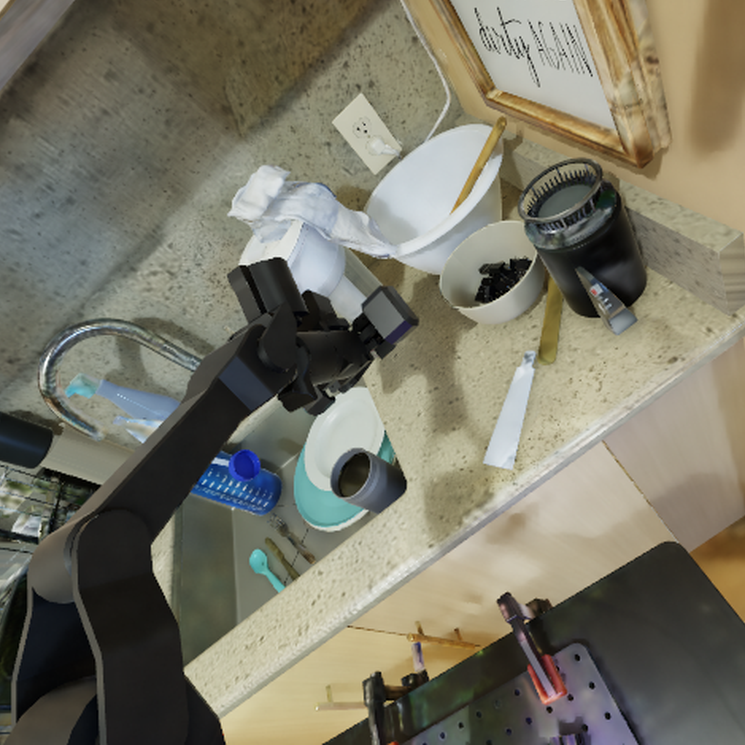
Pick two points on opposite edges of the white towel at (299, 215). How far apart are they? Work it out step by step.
Actual size ≈ 24.2 cm
Edges: (238, 191), (395, 253)
Apparent size = √((395 - 238)² + (253 - 191)²) = 169 px
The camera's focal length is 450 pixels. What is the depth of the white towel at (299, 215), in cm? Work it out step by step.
Distance from the camera = focal length × actual size / apparent size = 450 × 24.2 / 169 = 64.4 cm
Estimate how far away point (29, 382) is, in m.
0.878
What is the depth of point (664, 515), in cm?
85.3
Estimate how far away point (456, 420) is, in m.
0.636
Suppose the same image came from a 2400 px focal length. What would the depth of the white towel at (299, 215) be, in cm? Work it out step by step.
Distance from the camera = focal length × actual size / apparent size = 2400 × 24.2 / 169 = 343.7 cm
